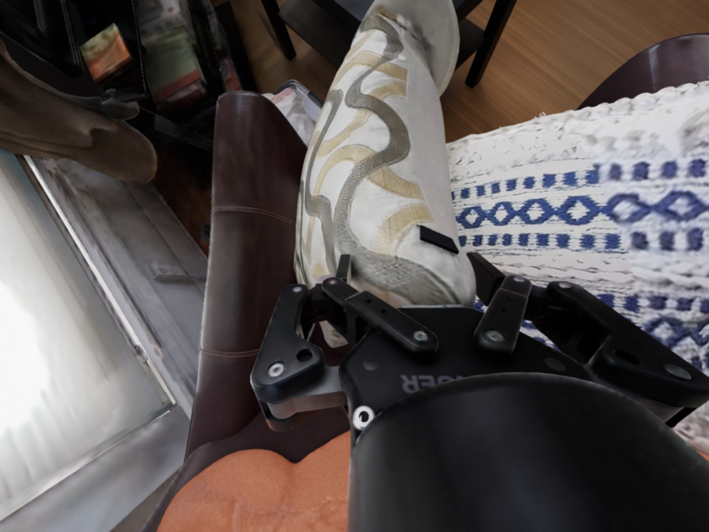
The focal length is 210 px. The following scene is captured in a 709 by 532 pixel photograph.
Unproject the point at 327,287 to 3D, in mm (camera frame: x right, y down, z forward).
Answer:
(-14, 11, 111)

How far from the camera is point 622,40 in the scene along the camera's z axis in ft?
3.097

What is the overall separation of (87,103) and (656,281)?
123.1 centimetres

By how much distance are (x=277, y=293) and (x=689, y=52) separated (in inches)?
29.68

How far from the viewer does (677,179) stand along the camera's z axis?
0.779ft

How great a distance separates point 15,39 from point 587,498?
1.039 m

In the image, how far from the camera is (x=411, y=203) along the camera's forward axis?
0.149 metres

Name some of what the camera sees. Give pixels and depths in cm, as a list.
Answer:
- package [174,59]: 80.4 cm

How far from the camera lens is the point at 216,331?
366 millimetres

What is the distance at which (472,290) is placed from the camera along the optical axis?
11.0cm

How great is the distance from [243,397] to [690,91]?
732 millimetres

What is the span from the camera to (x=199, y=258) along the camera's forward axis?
1.098 m

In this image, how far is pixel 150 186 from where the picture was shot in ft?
3.961

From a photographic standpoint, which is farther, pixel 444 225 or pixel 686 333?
pixel 686 333

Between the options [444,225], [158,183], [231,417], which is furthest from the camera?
[158,183]

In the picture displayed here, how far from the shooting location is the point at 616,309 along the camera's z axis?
9.93 inches

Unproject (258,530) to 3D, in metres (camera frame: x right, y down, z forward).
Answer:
(-0.106, 0.294, 0.233)

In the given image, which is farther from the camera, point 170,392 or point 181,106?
point 181,106
